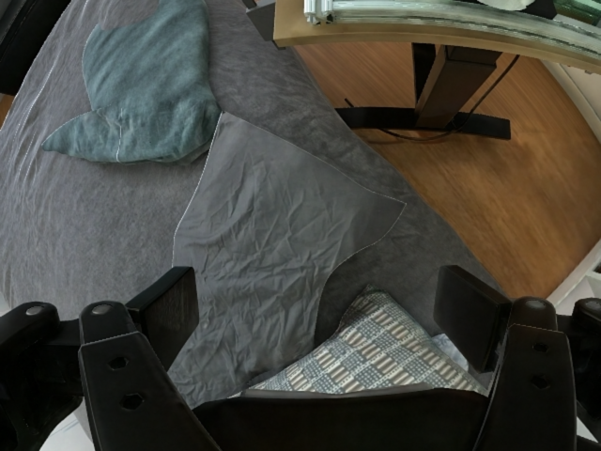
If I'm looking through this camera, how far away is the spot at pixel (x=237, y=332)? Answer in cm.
57.4cm

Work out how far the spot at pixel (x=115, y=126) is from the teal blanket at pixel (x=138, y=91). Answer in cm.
11.4cm

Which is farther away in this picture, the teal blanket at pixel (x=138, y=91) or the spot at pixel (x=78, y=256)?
the spot at pixel (x=78, y=256)

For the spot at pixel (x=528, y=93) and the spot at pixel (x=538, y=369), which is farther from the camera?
the spot at pixel (x=528, y=93)

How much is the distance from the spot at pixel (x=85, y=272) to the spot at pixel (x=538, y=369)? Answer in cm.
99.7cm

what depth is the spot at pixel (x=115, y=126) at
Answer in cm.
67.9cm

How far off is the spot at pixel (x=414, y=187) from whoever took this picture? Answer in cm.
102.8cm

